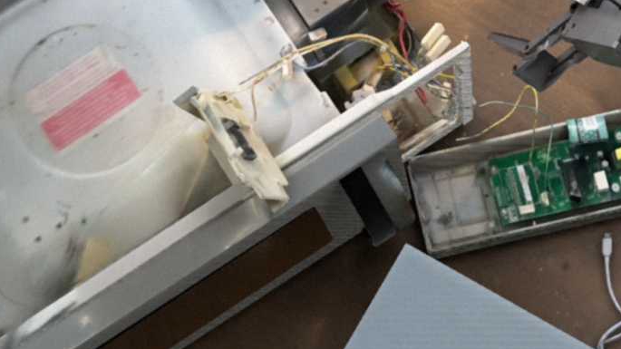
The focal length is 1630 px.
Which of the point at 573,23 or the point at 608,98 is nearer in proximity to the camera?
the point at 573,23

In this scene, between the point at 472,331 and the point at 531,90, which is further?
the point at 531,90

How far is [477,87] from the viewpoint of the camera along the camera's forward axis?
172.7 centimetres

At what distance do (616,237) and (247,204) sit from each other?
0.452m

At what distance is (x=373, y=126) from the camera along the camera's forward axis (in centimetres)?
142.8

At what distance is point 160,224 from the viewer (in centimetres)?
145.9

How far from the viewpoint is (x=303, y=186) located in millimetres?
1423

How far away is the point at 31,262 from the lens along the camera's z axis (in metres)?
1.450

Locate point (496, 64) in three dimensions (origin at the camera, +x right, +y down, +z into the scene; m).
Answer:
(0.197, -0.116, 1.730)

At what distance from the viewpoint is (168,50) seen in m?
1.472

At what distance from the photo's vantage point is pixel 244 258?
1.480m

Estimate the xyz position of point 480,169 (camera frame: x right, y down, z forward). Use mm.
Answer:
(177, -6, 1703)

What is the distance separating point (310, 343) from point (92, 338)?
1.084 feet

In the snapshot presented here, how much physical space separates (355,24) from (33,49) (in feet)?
1.007

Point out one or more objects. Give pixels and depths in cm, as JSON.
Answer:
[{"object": "cream plastic plate", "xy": [226, 116], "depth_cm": 139.7}, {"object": "control panel", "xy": [452, 208], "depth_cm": 169.7}]

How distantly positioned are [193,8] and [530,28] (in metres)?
0.423

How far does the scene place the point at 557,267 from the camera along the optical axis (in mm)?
1679

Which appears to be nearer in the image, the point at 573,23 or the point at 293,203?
the point at 573,23
